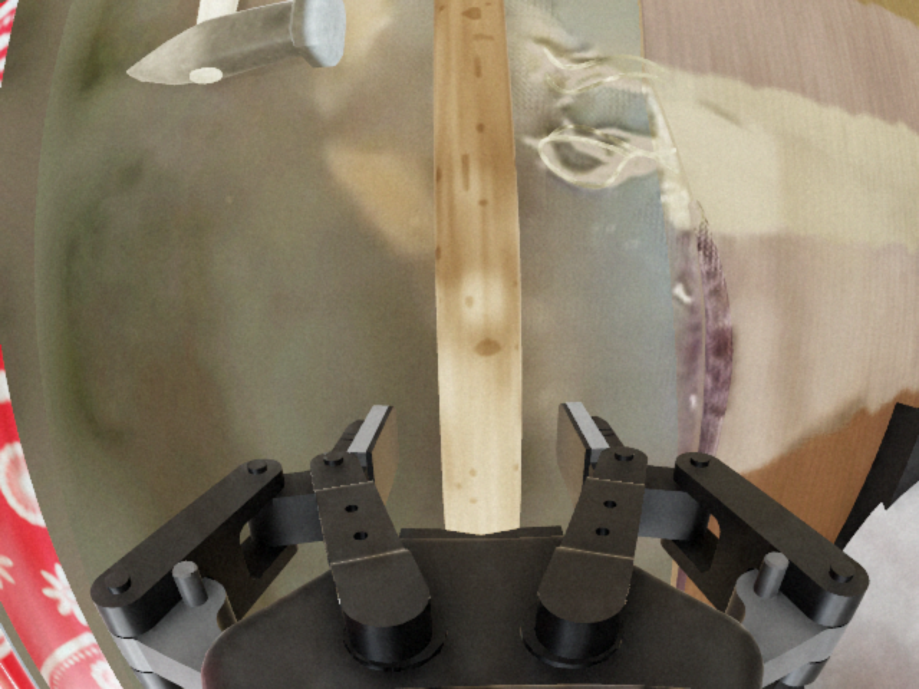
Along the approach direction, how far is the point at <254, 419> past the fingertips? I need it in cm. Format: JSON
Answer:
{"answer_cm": 2.1}
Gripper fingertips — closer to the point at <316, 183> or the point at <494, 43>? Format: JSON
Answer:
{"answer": "point at <316, 183>"}
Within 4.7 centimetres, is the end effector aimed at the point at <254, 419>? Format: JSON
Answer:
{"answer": false}
